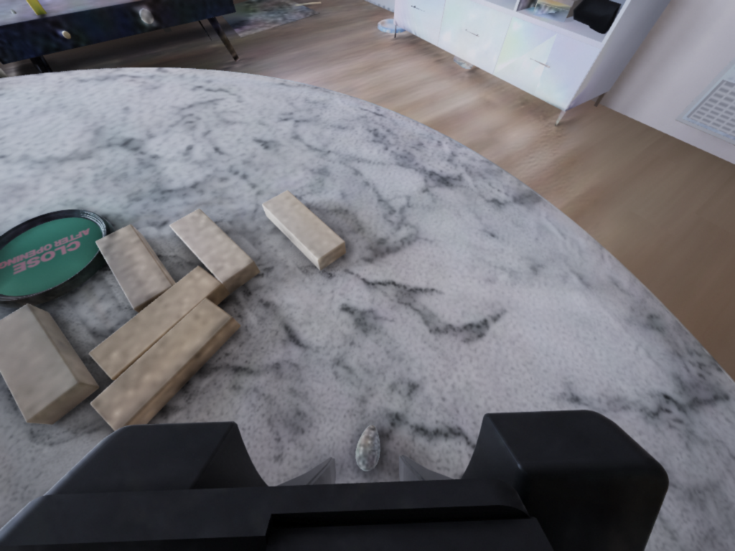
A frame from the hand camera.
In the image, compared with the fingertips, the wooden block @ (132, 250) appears higher.
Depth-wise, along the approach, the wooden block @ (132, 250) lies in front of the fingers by 94 mm.
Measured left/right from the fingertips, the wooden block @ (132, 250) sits 166 mm to the left.
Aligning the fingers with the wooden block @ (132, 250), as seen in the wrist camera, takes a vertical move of 89 mm up.
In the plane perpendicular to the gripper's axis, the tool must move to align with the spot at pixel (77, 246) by 220 mm to the left and 89 mm up.
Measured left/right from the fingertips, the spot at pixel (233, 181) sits 122 mm to the left.
